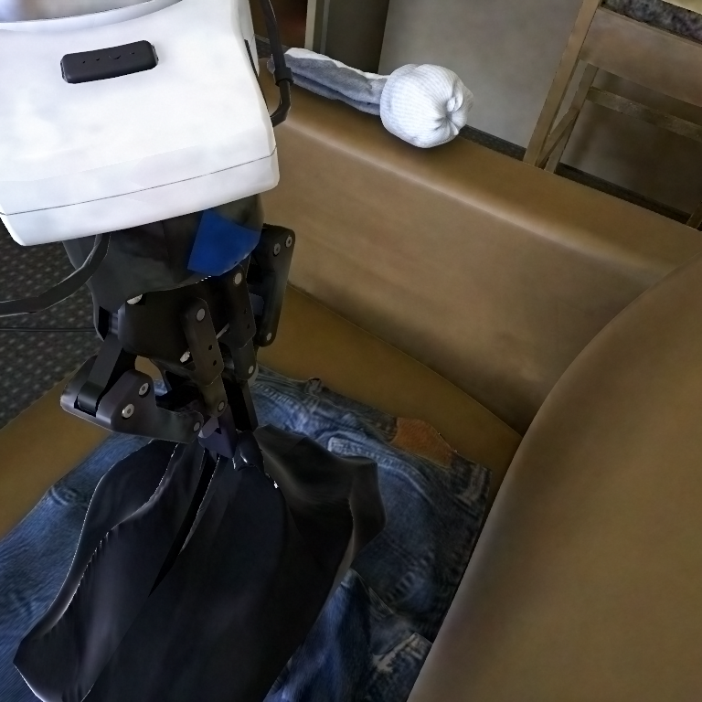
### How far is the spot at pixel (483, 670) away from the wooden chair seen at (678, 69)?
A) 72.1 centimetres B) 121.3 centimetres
B) 121.3 centimetres

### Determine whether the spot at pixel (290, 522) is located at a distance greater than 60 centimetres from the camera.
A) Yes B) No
B) No

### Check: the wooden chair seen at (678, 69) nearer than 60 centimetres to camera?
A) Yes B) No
B) No

